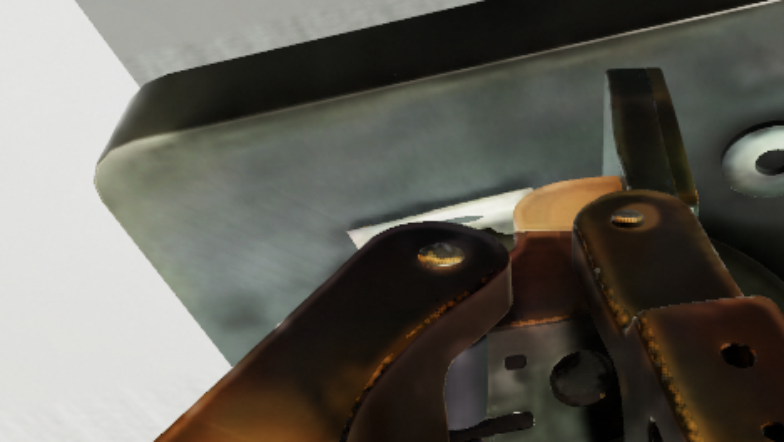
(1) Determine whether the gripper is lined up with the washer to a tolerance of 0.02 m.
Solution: Nope
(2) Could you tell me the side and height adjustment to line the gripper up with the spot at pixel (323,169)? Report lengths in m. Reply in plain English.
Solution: 0.069 m to the left and 0.041 m down should do it.
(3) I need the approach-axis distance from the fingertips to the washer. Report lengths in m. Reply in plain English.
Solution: Close to 0.064 m.
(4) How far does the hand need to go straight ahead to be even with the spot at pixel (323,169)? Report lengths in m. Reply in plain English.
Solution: 0.069 m from the fingertips.
